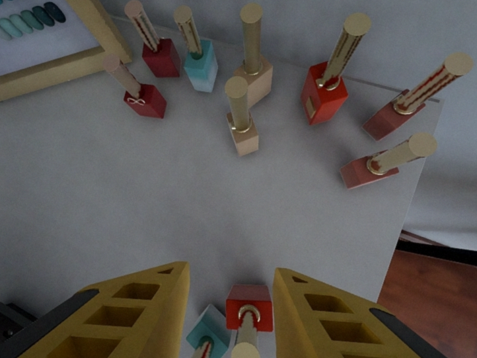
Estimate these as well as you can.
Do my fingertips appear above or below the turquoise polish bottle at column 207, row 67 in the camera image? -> The fingertips appear below the turquoise polish bottle at column 207, row 67 in the camera image.
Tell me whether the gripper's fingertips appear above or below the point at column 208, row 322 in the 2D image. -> The gripper's fingertips appear above the point at column 208, row 322 in the 2D image.
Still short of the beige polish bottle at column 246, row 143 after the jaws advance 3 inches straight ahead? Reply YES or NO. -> YES.
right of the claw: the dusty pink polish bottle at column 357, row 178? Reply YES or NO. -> YES.
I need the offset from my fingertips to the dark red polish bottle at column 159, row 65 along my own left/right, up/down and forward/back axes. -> To get to the dark red polish bottle at column 159, row 65: 3.3 inches left, 3.7 inches up and 7.8 inches forward.
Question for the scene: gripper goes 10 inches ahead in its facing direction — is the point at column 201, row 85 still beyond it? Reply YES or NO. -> NO.
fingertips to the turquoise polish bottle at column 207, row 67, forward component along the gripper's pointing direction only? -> Roughly 7.0 inches ahead of the tips.
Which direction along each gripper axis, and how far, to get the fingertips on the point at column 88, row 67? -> The hand-frame displacement from the fingertips to the point at column 88, row 67 is 7.0 inches left, 3.7 inches up and 8.7 inches forward.
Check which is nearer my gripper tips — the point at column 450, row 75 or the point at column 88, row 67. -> It's the point at column 450, row 75 that's closer.
